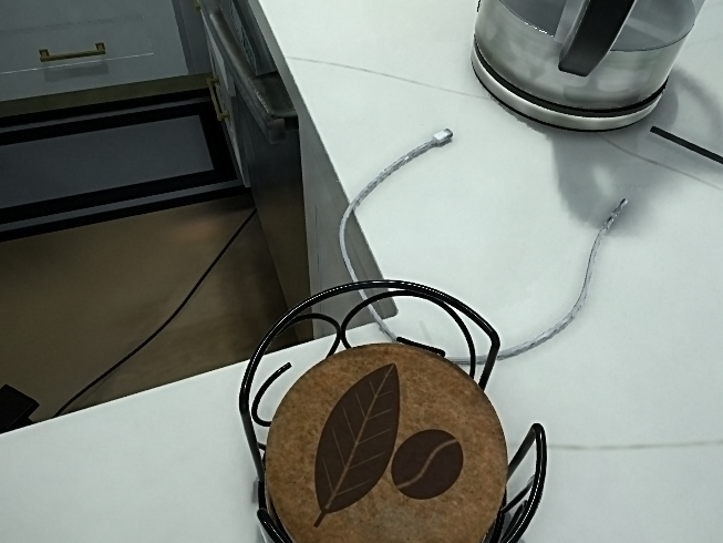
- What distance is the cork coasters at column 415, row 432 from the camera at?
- Around 24 cm
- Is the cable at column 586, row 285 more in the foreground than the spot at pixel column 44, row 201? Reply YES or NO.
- YES
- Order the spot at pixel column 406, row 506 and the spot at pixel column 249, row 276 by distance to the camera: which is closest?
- The spot at pixel column 406, row 506
